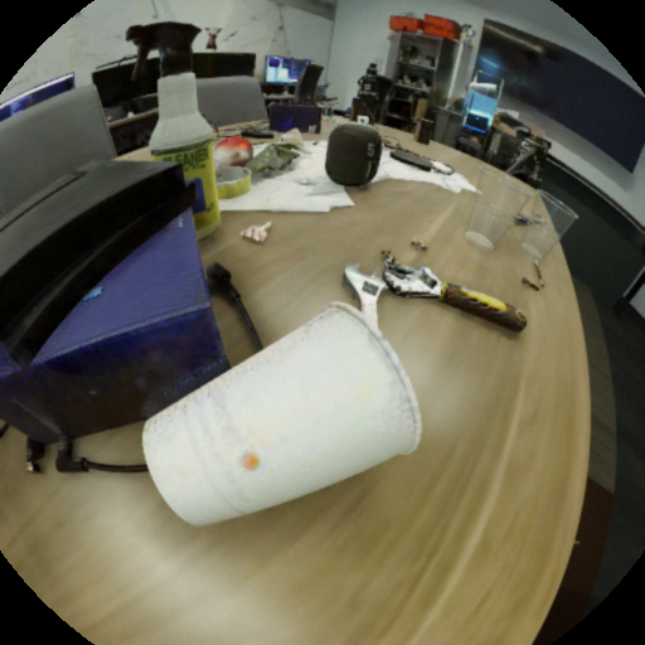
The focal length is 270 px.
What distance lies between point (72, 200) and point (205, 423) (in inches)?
6.04

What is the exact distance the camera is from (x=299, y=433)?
3.54 inches

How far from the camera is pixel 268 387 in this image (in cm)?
9.8

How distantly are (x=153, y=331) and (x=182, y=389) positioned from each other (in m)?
0.053

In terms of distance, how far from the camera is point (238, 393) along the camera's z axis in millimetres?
98

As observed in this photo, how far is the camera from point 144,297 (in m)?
0.108

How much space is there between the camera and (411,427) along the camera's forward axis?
10.0cm

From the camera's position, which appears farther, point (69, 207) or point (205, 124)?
point (205, 124)

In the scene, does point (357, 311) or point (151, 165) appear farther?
point (151, 165)

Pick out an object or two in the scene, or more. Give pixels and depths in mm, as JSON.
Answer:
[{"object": "clear plastic cup", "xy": [500, 203], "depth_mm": 286}, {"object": "dark rounded speaker", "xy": [359, 163], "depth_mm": 380}, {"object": "white paper cup", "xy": [280, 417], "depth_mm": 91}]

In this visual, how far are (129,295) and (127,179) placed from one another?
0.254 feet

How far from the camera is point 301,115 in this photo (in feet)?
2.359

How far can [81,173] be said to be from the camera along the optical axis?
5.75 inches

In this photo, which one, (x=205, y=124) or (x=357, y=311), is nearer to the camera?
(x=357, y=311)

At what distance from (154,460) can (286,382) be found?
0.064m

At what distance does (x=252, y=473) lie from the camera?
0.283 feet

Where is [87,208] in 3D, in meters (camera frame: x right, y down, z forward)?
(-0.119, -0.058, 0.093)

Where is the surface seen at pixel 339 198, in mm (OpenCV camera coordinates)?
(26, -190, 386)
